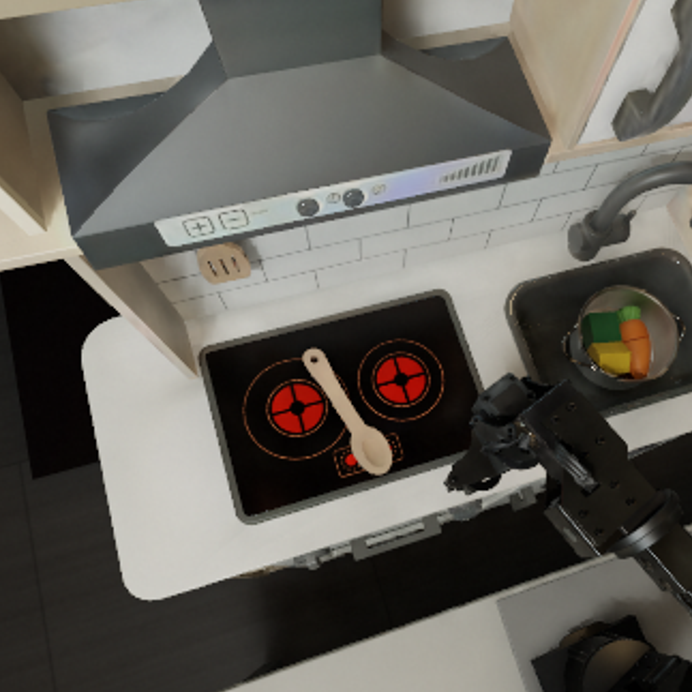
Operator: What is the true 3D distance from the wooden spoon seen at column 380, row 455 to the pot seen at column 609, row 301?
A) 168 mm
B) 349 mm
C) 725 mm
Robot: B) 349 mm
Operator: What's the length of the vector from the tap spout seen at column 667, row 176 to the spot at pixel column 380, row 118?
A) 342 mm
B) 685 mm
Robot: A) 342 mm
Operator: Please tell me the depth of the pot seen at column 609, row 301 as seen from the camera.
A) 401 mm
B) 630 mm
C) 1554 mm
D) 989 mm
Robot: B) 630 mm
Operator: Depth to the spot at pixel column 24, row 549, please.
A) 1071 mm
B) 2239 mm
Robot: A) 1071 mm
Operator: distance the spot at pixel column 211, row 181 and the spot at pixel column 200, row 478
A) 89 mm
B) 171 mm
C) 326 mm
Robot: C) 326 mm
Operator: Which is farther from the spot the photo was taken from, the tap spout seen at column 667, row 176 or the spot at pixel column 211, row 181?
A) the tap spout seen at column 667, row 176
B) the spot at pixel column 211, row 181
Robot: A) the tap spout seen at column 667, row 176
